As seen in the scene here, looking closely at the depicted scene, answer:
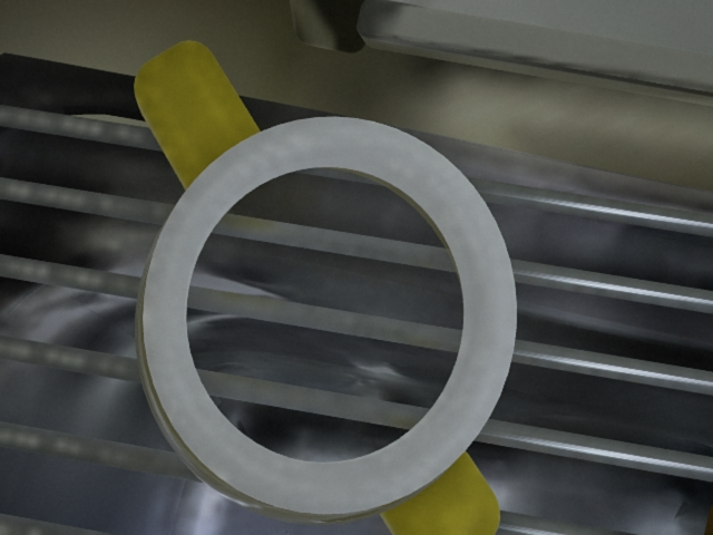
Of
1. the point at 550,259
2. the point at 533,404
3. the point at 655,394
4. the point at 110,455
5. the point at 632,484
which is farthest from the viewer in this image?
the point at 632,484

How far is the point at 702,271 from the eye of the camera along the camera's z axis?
0.18 meters

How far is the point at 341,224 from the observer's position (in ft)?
0.61

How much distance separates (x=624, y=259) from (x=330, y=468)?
0.10m

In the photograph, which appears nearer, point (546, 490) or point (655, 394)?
point (655, 394)

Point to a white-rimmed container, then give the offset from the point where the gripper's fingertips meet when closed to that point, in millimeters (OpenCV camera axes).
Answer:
(222, 156), offset (-25, -58, 48)

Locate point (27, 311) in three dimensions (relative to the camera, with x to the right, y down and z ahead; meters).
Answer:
(-0.087, 0.012, 0.185)

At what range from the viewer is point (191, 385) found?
12.6 cm

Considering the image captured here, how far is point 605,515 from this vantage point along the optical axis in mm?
351

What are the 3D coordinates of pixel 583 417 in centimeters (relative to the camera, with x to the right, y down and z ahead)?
(10.4, 6.9, 32.0)

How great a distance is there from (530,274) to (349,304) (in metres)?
0.06

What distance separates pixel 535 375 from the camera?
9.27 inches

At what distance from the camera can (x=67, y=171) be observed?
0.19 meters

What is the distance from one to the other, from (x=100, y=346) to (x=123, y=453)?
75mm

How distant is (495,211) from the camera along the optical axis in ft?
0.61

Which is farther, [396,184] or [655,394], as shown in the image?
[655,394]

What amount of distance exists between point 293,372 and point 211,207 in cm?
21.8

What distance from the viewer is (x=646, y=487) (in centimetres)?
35.3
